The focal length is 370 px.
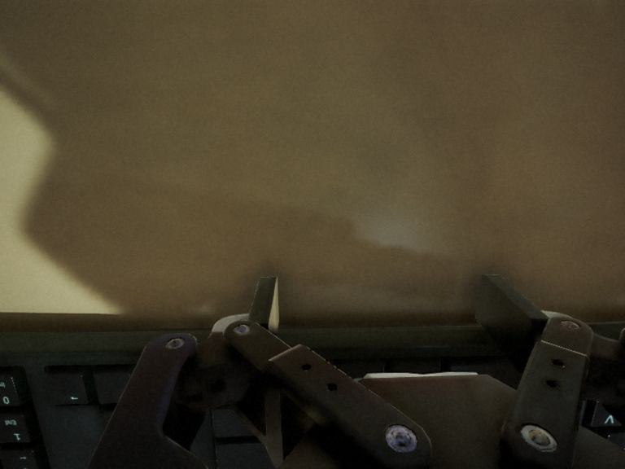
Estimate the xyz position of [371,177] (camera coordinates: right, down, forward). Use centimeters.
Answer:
(2.4, -2.3, 15.0)

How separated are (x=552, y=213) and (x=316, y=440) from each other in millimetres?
139

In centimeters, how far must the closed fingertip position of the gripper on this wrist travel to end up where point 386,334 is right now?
2.4

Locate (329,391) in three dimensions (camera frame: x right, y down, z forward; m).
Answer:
(0.004, 0.034, 0.080)

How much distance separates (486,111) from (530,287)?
0.271ft

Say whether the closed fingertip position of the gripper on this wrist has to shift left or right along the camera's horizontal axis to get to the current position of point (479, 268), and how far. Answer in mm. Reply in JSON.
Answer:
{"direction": "right", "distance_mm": 47}

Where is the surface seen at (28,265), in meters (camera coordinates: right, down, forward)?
(-0.122, 0.013, 0.158)

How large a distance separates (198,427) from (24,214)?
0.378ft

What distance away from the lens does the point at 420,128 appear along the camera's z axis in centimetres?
14.5

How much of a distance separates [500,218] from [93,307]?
183 millimetres

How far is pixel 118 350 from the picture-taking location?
0.15 metres

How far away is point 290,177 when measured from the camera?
0.15m

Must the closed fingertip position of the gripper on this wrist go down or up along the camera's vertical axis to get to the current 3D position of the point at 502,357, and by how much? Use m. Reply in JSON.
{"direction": "down", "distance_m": 0.030}

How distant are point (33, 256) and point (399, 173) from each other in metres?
0.16

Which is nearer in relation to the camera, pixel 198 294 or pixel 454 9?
pixel 454 9

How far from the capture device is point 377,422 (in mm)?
72

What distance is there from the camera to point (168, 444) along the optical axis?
7.3 centimetres

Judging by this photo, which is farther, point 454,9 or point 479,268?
point 479,268

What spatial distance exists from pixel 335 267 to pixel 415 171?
0.05 meters

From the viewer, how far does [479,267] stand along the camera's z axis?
0.16 meters

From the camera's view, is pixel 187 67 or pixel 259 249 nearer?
pixel 187 67

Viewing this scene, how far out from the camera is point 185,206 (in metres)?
0.15

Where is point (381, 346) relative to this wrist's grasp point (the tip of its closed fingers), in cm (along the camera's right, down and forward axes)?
(0.1, 2.4, -1.7)

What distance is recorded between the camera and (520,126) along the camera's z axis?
5.74 inches

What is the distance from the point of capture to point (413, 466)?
0.210ft
